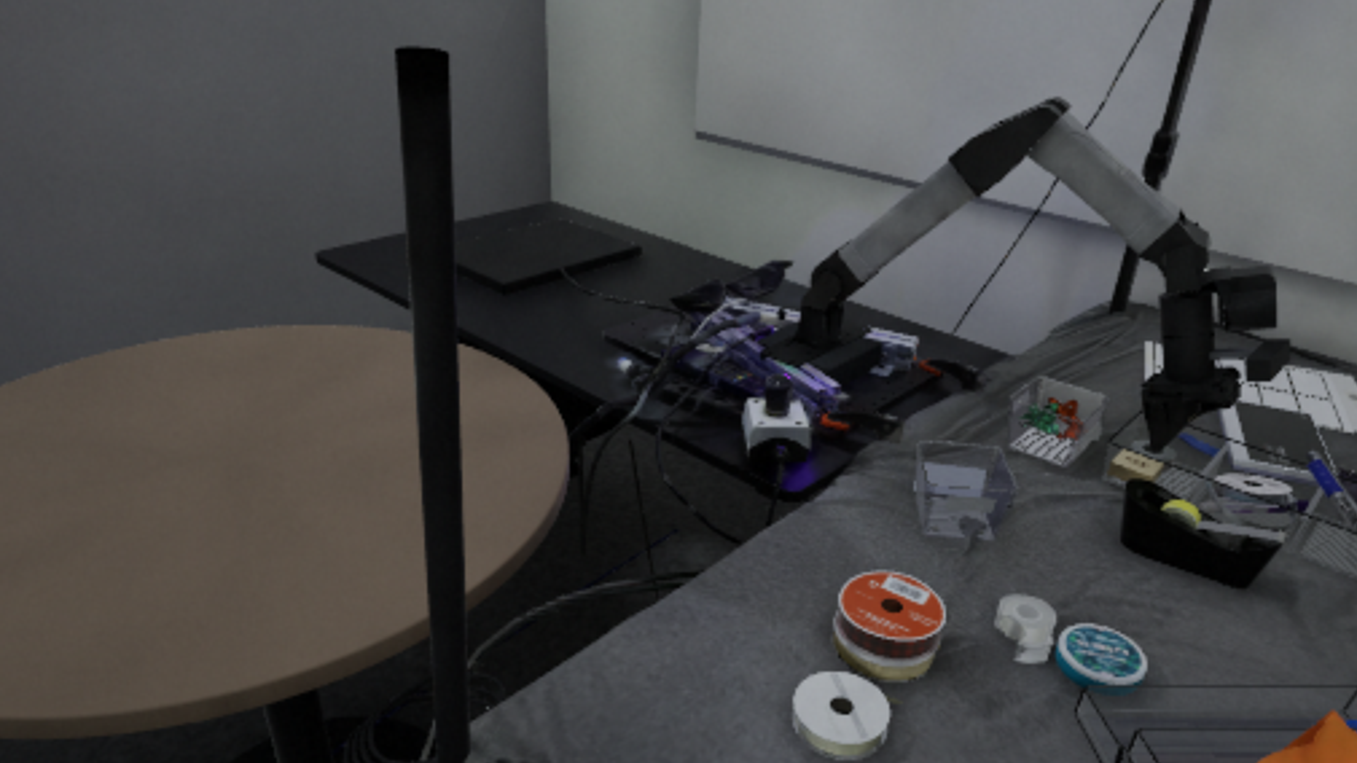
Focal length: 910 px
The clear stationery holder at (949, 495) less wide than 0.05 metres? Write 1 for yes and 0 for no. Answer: 0
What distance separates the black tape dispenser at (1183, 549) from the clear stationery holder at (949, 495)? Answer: about 0.260 metres
